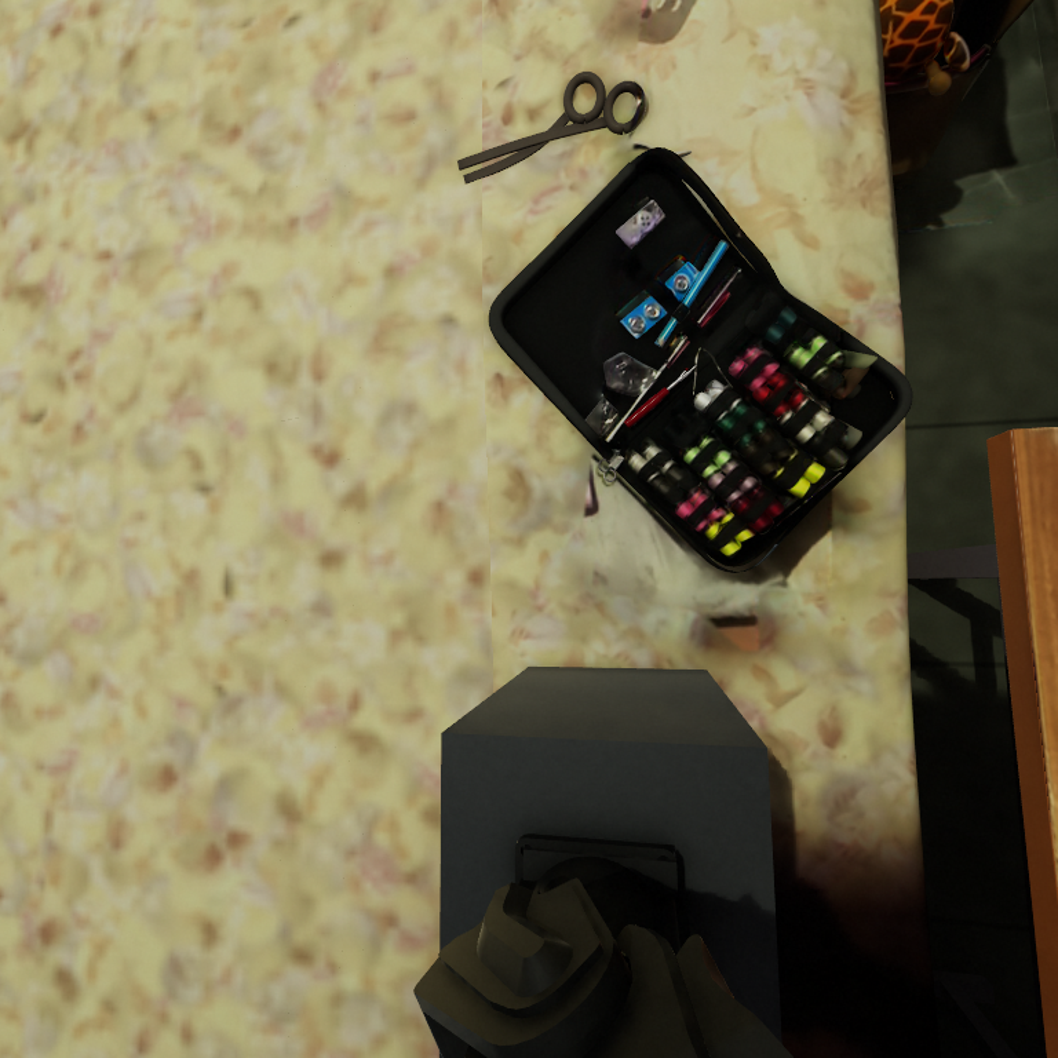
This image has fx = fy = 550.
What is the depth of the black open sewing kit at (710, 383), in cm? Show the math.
Real size ≈ 27.7 cm
Endpoints: (558, 234), (825, 496)
Size in the image = sqrt((825 - 558)^2 + (496 - 234)^2) = 374 px
Distance = focal length * real size / size in the image = 550 * 27.7 / 374 = 40.7 cm
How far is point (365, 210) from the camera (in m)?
0.485
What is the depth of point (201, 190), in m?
0.521
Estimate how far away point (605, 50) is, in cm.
45.5
